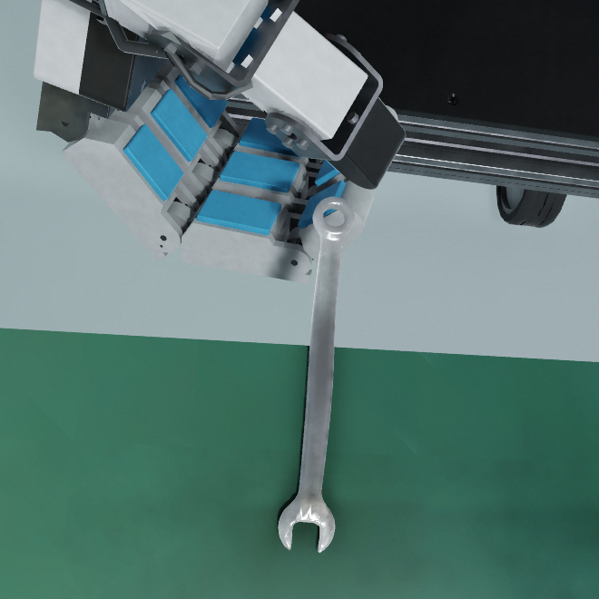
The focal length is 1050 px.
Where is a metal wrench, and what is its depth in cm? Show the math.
Position in the image: (319, 370)
Edge pixels: (306, 521), (336, 197)
Size in pixels = sqrt((336 - 306)^2 + (521 - 197)^2) = 325 px
Real size ≈ 11.8 cm
Distance from the camera = focal length * real size / size in pixels = 1050 * 11.8 / 325 = 38.1 cm
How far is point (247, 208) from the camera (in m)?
0.444
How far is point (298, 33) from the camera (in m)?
0.341
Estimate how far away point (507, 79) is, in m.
0.858
